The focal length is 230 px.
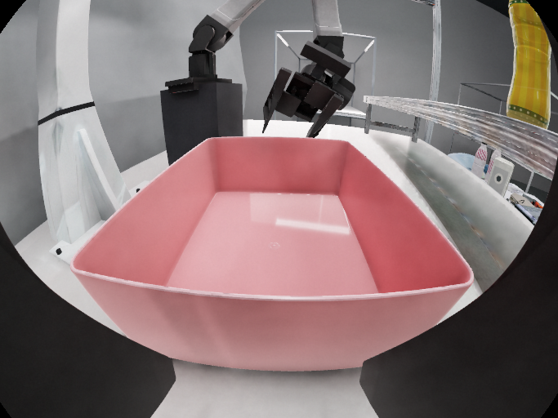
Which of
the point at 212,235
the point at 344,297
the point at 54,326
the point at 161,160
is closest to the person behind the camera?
the point at 54,326

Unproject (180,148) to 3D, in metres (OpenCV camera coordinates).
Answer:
(-0.215, -0.136, 0.461)

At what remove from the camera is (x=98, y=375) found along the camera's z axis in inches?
1.23

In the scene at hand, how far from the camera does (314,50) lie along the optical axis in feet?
1.076

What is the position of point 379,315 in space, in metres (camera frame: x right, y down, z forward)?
(0.048, 0.050, 0.094)

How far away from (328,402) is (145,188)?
0.231 meters

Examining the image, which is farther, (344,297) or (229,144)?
(229,144)

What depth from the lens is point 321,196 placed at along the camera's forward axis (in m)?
0.399

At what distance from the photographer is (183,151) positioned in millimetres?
464

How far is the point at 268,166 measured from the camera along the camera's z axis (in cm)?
38.7

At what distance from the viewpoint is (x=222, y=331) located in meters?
0.103

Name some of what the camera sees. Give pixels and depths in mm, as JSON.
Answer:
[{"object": "pink basket", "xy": [328, 216], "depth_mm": 338}]

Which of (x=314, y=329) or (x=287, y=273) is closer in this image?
(x=314, y=329)

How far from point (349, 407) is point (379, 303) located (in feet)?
0.334

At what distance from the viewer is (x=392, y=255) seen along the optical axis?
19.3 cm

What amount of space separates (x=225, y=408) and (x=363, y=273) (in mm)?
189

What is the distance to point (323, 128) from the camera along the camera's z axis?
3.677ft

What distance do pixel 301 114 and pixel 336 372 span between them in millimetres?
432
